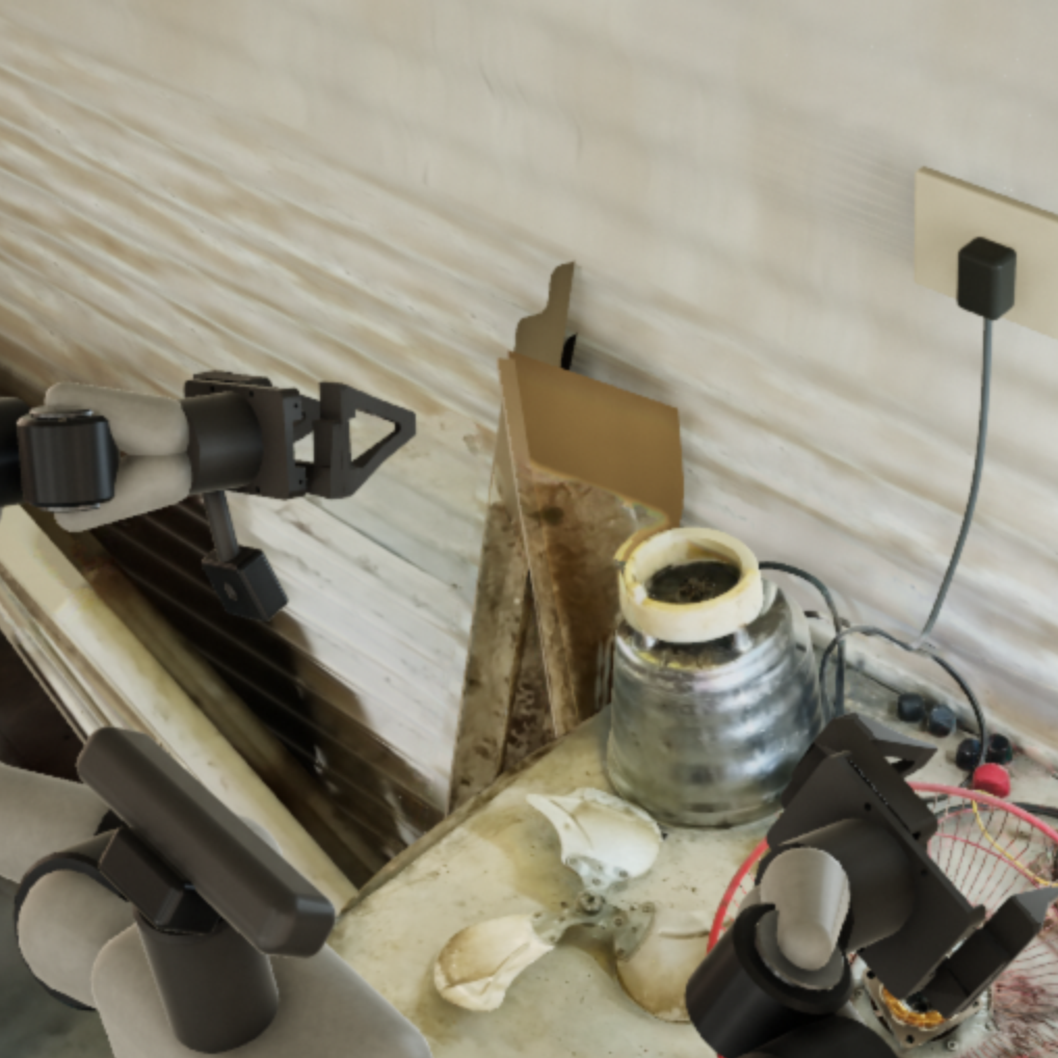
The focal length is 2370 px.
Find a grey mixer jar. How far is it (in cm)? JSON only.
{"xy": [753, 691], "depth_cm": 176.0}
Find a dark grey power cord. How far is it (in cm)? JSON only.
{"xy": [980, 283], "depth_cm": 155.9}
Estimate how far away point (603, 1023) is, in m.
1.72
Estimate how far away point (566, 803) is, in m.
1.85
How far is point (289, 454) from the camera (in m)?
1.38
